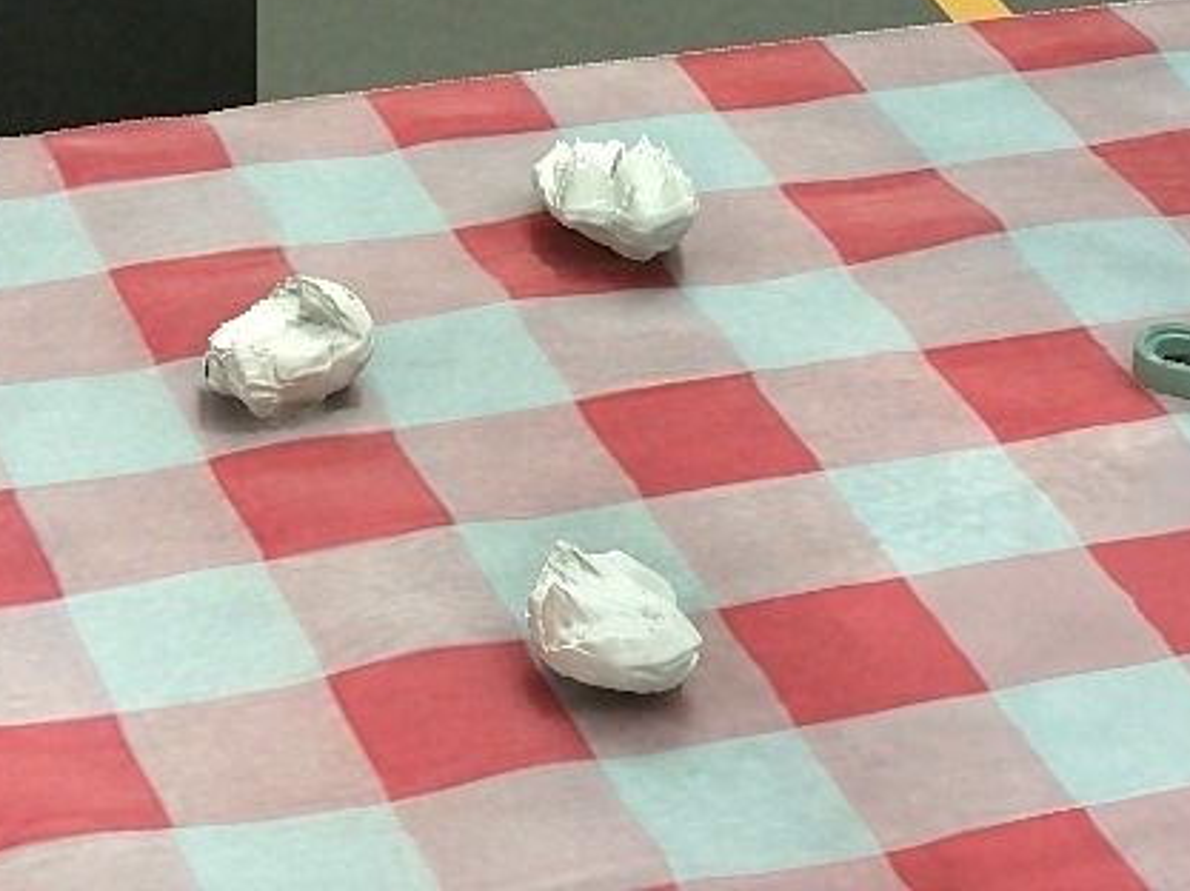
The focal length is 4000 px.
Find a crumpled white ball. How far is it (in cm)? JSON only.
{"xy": [629, 612], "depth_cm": 75.0}
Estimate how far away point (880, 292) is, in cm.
90.7
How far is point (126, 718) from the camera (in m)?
0.747
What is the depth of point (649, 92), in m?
0.987
